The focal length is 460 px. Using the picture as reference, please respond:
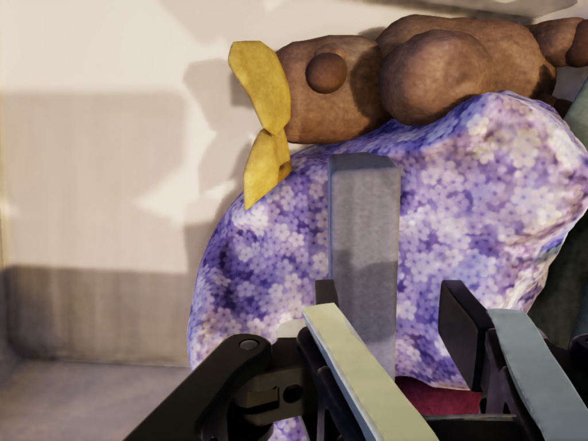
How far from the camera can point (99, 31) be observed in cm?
27.4

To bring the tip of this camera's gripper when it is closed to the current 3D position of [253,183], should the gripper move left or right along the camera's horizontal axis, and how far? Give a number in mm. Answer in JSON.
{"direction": "left", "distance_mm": 54}

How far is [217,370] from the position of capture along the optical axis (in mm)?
109

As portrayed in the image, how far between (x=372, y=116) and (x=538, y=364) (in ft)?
0.562

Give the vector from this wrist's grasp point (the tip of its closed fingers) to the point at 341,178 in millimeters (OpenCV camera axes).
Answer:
(-15, -50, 15)

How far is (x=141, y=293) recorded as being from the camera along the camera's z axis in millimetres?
317

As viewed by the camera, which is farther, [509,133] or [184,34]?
[184,34]

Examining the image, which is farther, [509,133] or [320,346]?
[509,133]

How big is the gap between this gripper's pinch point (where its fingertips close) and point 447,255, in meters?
0.061

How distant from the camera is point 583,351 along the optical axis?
116mm

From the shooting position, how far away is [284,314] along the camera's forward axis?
244 mm

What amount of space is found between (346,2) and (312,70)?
0.266 feet

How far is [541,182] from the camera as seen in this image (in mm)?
178

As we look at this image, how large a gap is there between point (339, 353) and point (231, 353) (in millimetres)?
31

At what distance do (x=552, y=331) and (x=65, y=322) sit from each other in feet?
1.001

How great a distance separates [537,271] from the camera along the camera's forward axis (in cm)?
20.1

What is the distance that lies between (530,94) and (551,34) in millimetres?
30

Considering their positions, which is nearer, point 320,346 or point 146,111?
point 320,346

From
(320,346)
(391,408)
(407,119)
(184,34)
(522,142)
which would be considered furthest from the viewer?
(184,34)

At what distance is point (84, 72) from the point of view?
0.916 feet

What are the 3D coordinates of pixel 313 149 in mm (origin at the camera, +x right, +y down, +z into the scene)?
(12, -44, 281)

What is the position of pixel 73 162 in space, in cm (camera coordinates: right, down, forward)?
(-14.1, -3.7, 29.2)

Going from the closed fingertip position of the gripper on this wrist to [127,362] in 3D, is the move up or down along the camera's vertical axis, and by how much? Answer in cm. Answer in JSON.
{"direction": "down", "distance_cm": 7.0}

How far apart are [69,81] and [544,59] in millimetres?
272

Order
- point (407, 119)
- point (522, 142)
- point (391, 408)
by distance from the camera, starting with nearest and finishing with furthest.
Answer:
point (391, 408) → point (522, 142) → point (407, 119)

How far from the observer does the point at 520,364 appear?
0.097 metres

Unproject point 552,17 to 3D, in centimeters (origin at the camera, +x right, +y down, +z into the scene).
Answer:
(15.7, -12.3, 27.7)
